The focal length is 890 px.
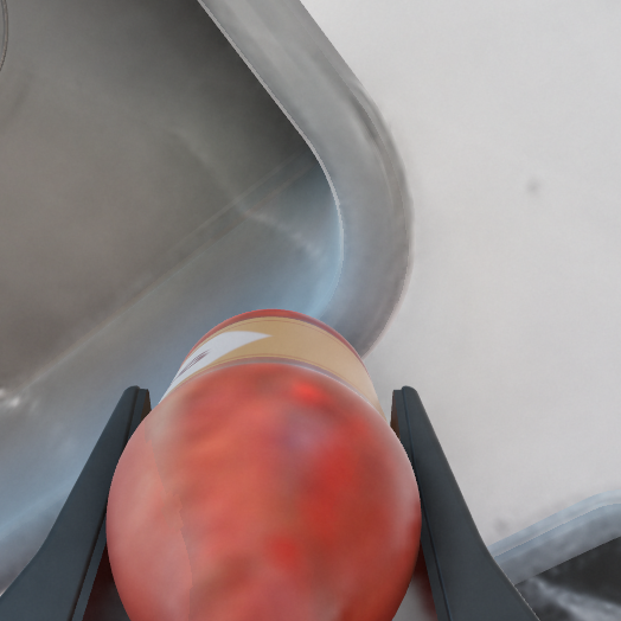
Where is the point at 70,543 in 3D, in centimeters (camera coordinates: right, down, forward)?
(-2.6, 2.5, 9.4)

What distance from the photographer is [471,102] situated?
0.15 m

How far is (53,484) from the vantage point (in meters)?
0.20

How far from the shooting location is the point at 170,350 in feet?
0.67

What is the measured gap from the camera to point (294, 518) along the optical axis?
7.7 cm

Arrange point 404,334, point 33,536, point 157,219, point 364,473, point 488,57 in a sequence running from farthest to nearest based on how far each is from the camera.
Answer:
point 157,219
point 33,536
point 404,334
point 488,57
point 364,473

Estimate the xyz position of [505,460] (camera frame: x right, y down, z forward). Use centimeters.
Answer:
(3.8, 2.9, 17.3)

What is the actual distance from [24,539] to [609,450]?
127 mm

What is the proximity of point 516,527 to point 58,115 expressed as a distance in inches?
5.95

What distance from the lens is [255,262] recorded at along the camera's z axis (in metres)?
0.20

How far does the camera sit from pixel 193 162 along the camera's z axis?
22.8cm

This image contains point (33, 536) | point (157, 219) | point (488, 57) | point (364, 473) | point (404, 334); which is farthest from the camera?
point (157, 219)

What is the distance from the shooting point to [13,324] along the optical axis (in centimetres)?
25.8

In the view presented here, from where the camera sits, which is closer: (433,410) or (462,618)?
(462,618)

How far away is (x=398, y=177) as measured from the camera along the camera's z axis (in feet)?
0.50

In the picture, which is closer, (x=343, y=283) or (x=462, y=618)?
(x=462, y=618)

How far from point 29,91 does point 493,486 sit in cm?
15.2

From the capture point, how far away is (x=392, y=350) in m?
0.17

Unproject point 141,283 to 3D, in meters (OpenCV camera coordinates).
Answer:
(-0.046, -0.007, 0.244)

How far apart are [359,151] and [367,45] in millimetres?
17

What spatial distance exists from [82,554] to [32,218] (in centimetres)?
16.7

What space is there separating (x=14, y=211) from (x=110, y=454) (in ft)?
0.51

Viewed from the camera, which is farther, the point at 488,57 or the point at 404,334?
the point at 404,334
